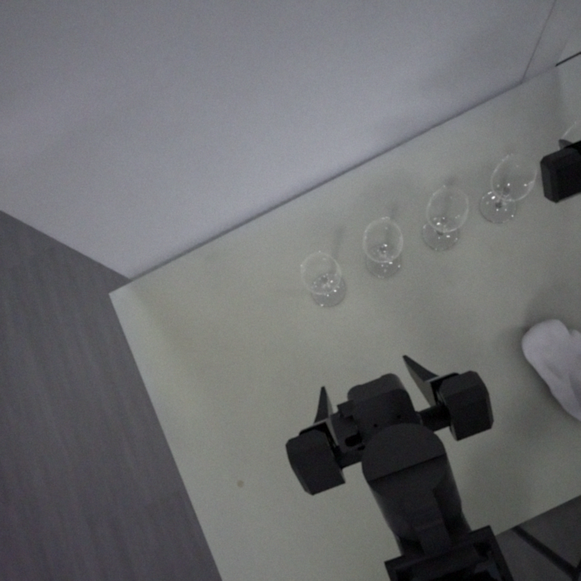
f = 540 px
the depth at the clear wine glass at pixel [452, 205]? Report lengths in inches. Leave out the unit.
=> 31.5
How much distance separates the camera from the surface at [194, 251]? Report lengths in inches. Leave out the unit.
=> 36.9
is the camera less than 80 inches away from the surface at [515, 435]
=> yes
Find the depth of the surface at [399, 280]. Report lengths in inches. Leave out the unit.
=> 34.1
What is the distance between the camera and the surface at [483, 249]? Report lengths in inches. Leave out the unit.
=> 33.7
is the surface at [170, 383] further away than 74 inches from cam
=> no
